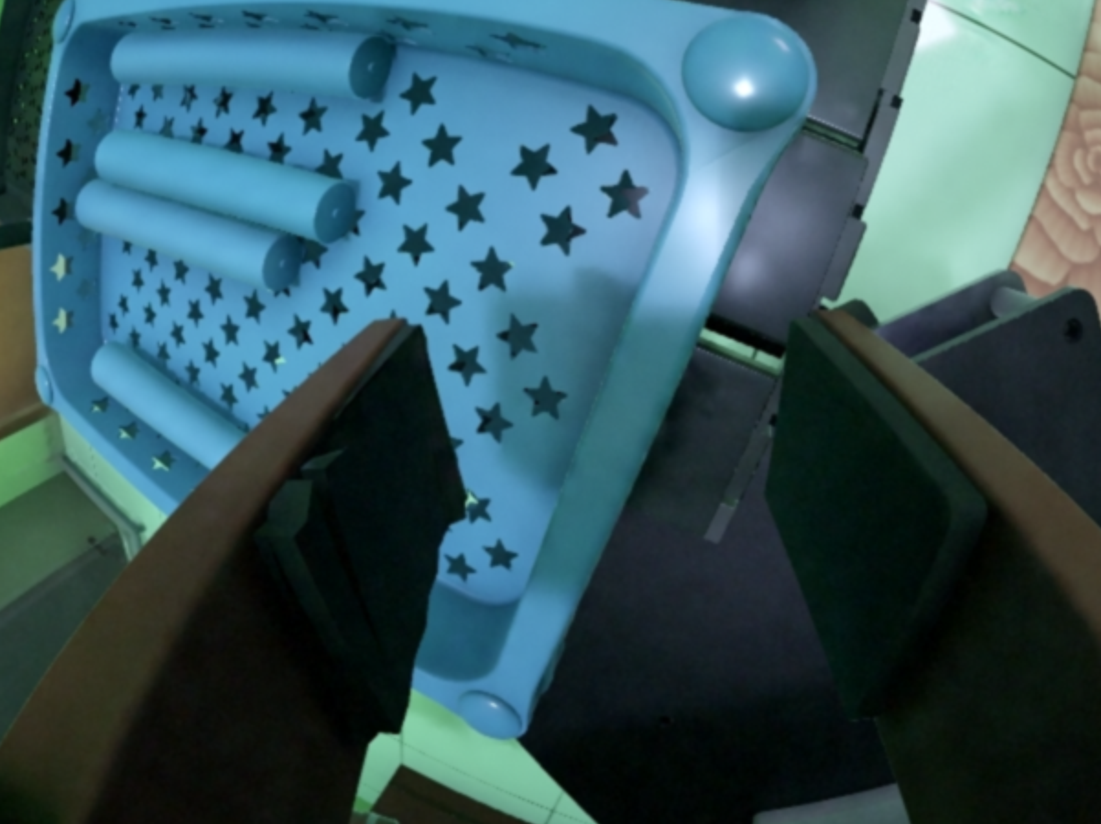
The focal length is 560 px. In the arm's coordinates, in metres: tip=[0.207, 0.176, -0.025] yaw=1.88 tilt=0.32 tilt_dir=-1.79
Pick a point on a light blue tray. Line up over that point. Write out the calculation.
Light blue tray: pixel (548, 489)
Where the gripper would land: (657, 355)
Error right in the picture ≈ -0.035 m
Error up in the picture ≈ -0.048 m
Picture right, in the arm's axes = (cos(yaw), sin(yaw)) = (cos(1.88), sin(1.88)) = (-0.304, 0.953)
Picture up, in the arm's axes = (-sin(yaw), cos(yaw)) = (-0.953, -0.304)
Move = error right × picture right + error up × picture up = -0.035 × (-0.304, 0.953) + (-0.048) × (-0.953, -0.304) = (0.056, -0.019) m
New position = tip + move = (0.207, 0.176) + (0.056, -0.019) = (0.263, 0.157) m
Distance to move = √(0.056² + (-0.019)²) = 0.059 m
Already lined up (within 0.02 m)? 0.059 ≥ 0.02, so no
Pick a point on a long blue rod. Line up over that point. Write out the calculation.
Long blue rod: pixel (231, 65)
Where the gripper would land: (657, 355)
Error right in the picture ≈ -0.122 m
Error up in the picture ≈ 0.082 m
Picture right, in the arm's axes = (cos(yaw), sin(yaw)) = (cos(1.88), sin(1.88)) = (-0.304, 0.953)
Picture up, in the arm's axes = (-sin(yaw), cos(yaw)) = (-0.953, -0.304)
Move = error right × picture right + error up × picture up = -0.122 × (-0.304, 0.953) + 0.082 × (-0.953, -0.304) = (-0.041, -0.141) m
New position = tip + move = (0.207, 0.176) + (-0.041, -0.141) = (0.166, 0.035) m
Distance to move = √((-0.041)² + (-0.141)²) = 0.147 m
Already lined up (within 0.02 m)? 0.147 ≥ 0.02, so no
